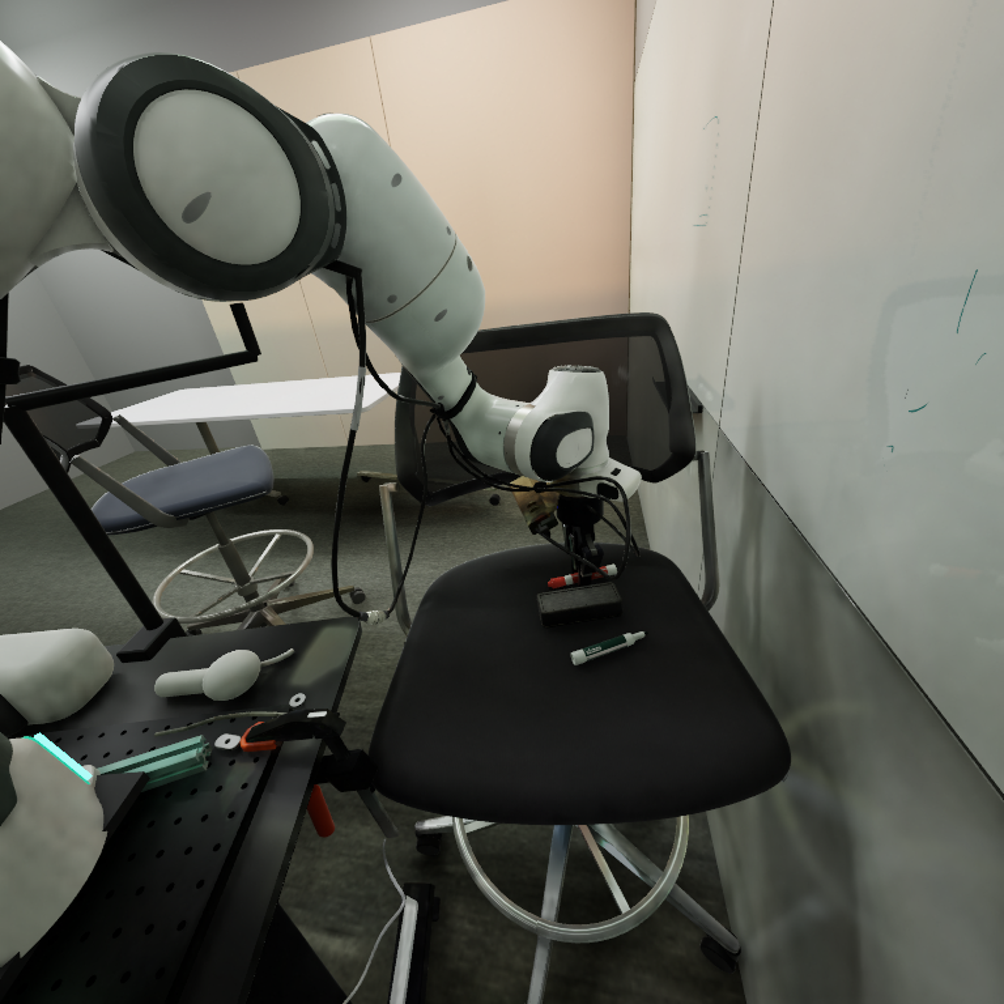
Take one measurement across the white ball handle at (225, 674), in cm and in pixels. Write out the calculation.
Actual size ≈ 5.2 cm
Endpoints: (219, 657), (233, 697)
Size in the image = sqrt((233 - 219)^2 + (697 - 657)^2) = 42 px
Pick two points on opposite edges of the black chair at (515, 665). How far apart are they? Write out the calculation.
Actual size ≈ 46.7 cm
Endpoints: (389, 685), (722, 633)
Size in the image = sqrt((722 - 389)^2 + (685 - 633)^2) = 337 px
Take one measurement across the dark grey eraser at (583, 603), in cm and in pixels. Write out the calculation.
Actual size ≈ 12.9 cm
Endpoints: (538, 611), (622, 598)
Size in the image = sqrt((622 - 538)^2 + (611 - 598)^2) = 85 px
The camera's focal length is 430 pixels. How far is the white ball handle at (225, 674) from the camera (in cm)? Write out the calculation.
Distance = focal length * actual size / size in the image = 430 * 5.2 / 42 = 53.2 cm
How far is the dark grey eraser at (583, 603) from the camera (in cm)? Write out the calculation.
Distance = focal length * actual size / size in the image = 430 * 12.9 / 85 = 65.3 cm
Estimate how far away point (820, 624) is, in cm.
51.9
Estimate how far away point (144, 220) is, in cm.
19.8
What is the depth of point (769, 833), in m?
0.686
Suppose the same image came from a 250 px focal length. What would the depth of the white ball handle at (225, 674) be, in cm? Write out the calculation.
Distance = focal length * actual size / size in the image = 250 * 5.2 / 42 = 31.0 cm
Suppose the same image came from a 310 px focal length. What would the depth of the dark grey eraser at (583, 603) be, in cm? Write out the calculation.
Distance = focal length * actual size / size in the image = 310 * 12.9 / 85 = 47.0 cm
